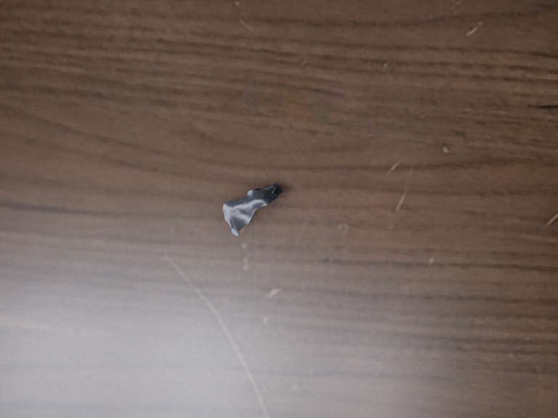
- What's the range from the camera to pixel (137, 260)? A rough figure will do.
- 12 inches.
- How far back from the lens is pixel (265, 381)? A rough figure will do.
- 12 inches.
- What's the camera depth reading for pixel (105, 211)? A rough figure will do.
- 12 inches.
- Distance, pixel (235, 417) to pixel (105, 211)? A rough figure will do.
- 4 inches.
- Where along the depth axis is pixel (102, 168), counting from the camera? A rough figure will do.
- 12 inches.
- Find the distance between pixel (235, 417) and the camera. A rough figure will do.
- 12 inches.
